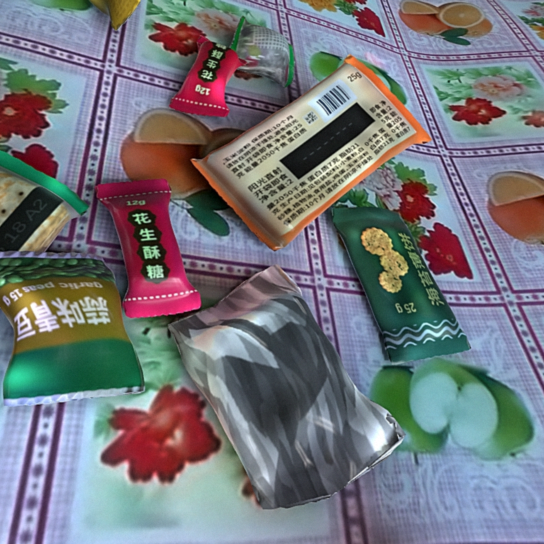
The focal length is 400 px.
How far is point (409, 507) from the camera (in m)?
0.174
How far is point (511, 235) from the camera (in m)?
0.264
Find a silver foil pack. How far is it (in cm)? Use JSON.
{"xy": [280, 387], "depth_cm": 15.2}
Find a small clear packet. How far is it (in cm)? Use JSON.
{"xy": [246, 42], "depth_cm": 27.0}
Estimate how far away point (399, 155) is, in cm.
29.1
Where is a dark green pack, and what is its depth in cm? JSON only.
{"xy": [411, 295], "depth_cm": 21.9}
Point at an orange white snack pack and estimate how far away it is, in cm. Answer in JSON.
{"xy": [300, 150], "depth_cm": 21.3}
